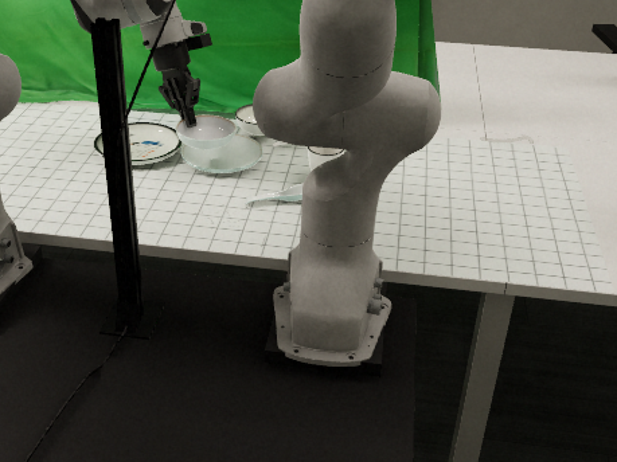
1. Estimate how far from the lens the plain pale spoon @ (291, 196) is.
Approx. 1.57m
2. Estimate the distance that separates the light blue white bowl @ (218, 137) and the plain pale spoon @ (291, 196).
Approx. 0.23m
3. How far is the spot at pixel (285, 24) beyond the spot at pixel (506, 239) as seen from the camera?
Approx. 0.34m
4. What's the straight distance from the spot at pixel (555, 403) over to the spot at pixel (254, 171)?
Approx. 1.11m
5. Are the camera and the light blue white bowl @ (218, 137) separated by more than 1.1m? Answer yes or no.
Yes
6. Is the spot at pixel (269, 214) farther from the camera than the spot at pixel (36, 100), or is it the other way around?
The spot at pixel (36, 100)
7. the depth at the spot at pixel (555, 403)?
Approx. 2.22m
